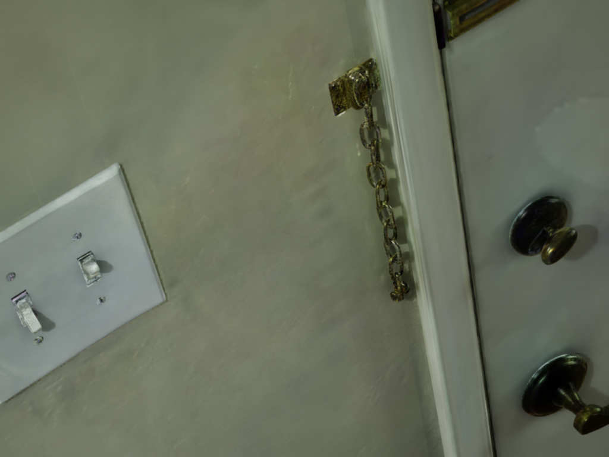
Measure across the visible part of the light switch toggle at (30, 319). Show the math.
Actual span ≈ 2.0 cm
Edges: (21, 303), (37, 332)
Span in pixels = √((37 - 21)² + (332 - 303)²) = 33 px
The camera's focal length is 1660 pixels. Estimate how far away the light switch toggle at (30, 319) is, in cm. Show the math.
Depth = focal length · actual span / span in pixels = 1660 · 2.0 / 33 = 100.6 cm
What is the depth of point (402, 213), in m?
1.168
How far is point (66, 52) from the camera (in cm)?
91.4
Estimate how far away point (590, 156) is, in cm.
126.3
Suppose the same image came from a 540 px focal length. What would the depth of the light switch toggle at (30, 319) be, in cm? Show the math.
Depth = focal length · actual span / span in pixels = 540 · 2.0 / 33 = 32.7 cm
